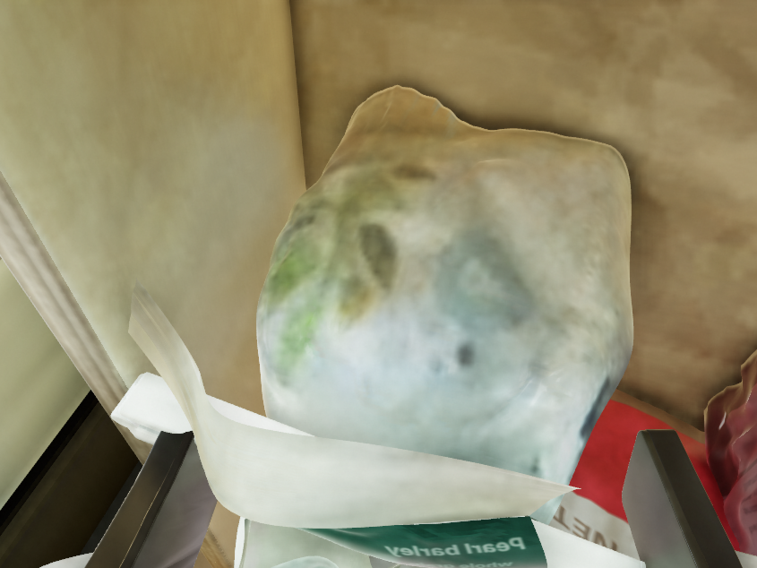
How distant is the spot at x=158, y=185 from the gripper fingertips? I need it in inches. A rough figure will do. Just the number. 3
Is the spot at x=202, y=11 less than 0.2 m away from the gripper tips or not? Yes
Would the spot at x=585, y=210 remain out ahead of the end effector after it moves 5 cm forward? No
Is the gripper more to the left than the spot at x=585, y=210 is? Yes
